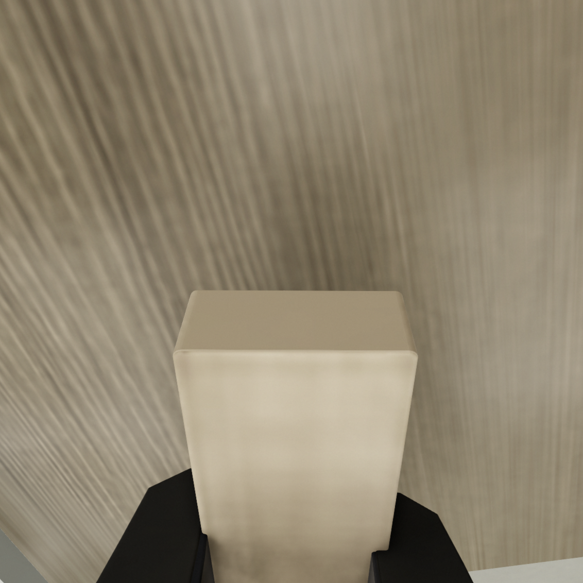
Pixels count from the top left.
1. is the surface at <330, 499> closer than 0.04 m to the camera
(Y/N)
N
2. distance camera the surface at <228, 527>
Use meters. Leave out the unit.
0.086
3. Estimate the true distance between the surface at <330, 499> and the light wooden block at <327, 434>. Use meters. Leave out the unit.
0.014
